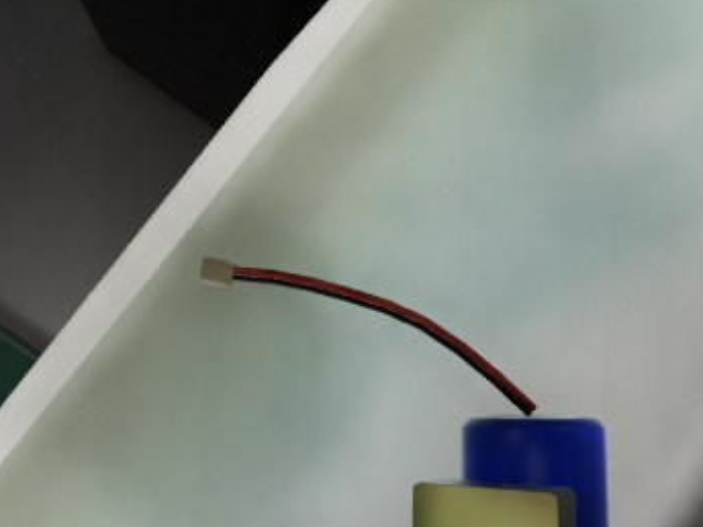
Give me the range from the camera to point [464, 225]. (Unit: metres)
Close to 0.162 metres.

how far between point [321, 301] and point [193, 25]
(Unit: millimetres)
My estimate is 324 millimetres.

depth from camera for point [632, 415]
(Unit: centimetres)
I'd say 16.1 centimetres.

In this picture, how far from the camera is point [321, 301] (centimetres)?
About 15.8 centimetres.

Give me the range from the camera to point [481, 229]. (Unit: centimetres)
Maybe 16.2 centimetres.

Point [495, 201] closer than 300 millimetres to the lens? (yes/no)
yes

